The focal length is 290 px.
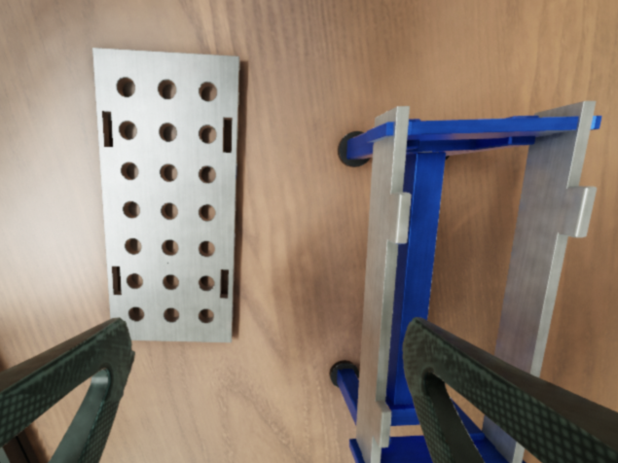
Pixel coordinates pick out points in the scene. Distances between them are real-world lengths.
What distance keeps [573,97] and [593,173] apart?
53 mm

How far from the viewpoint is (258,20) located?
0.175m

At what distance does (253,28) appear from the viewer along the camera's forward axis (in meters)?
0.175

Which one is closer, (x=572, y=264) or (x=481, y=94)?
(x=481, y=94)

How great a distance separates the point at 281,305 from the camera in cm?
20.8

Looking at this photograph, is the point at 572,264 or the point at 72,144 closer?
the point at 72,144

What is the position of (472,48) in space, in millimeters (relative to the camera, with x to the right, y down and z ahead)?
(92, -112, 208)

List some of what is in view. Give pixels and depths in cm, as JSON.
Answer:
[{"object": "plate", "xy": [109, 82], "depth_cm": 15.2}, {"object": "notched bar", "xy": [554, 202], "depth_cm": 14.7}]

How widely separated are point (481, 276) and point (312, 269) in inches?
4.85

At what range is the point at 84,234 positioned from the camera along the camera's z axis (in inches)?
6.61

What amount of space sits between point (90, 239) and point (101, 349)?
0.459 ft

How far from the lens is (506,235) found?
0.778 ft

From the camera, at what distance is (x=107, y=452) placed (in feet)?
0.641

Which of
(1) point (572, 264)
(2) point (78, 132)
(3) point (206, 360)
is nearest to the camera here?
(2) point (78, 132)

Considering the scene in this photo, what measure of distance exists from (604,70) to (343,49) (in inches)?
6.62

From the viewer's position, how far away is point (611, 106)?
237 mm

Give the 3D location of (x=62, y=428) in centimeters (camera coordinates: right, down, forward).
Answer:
(-19.6, 15.4, 18.4)

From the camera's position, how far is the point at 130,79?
6.10 inches
